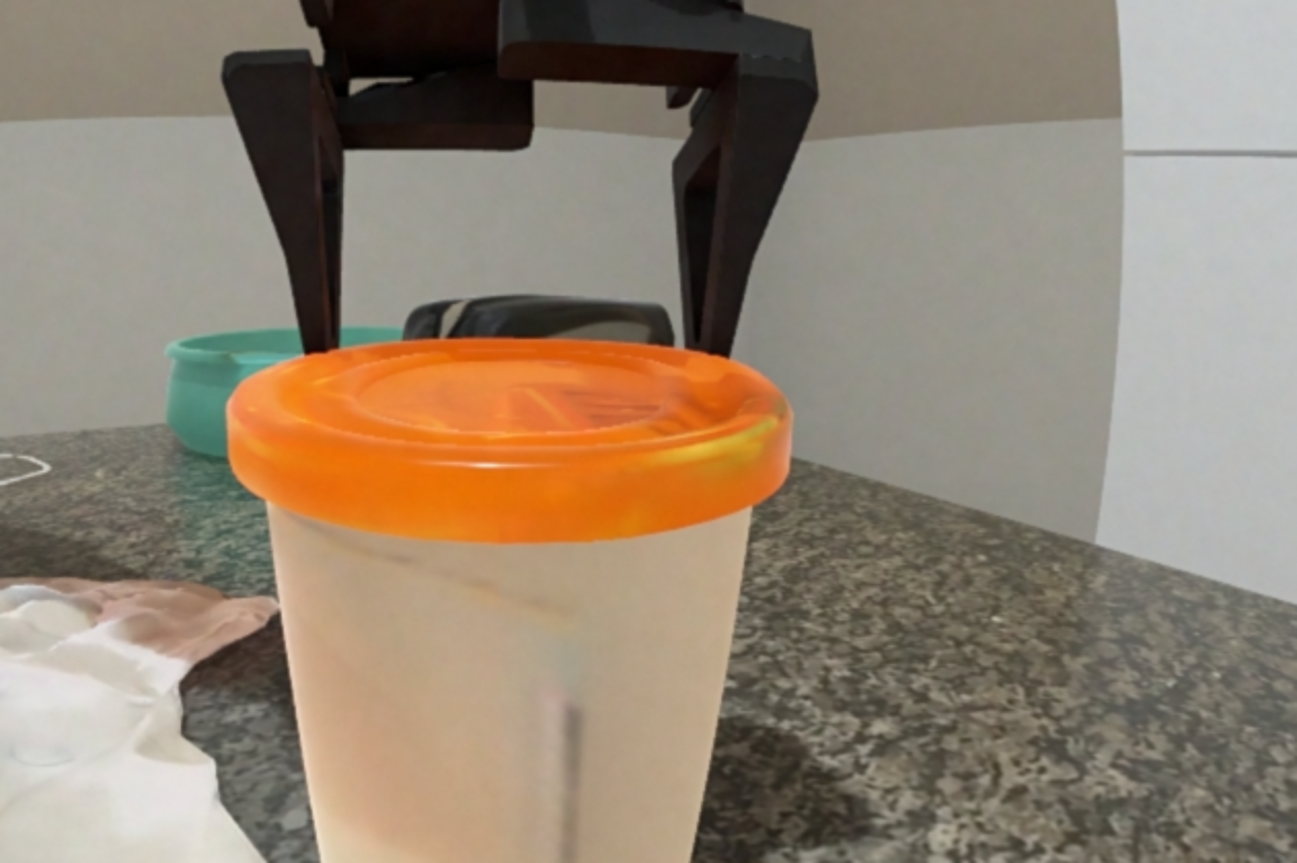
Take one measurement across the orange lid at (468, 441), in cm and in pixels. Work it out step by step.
Real span ~ 8.0 cm
Edges: (228, 441), (791, 441)
Span in pixels = 791 - 228 = 563 px
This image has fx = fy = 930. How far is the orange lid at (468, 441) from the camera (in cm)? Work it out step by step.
Depth = focal length * real span / span in pixels = 930 * 8.0 / 563 = 13.2 cm
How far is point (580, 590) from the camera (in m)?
0.12
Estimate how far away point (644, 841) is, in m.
0.14
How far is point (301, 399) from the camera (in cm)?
15.9
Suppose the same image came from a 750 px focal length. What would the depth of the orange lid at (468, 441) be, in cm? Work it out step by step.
Depth = focal length * real span / span in pixels = 750 * 8.0 / 563 = 10.7 cm
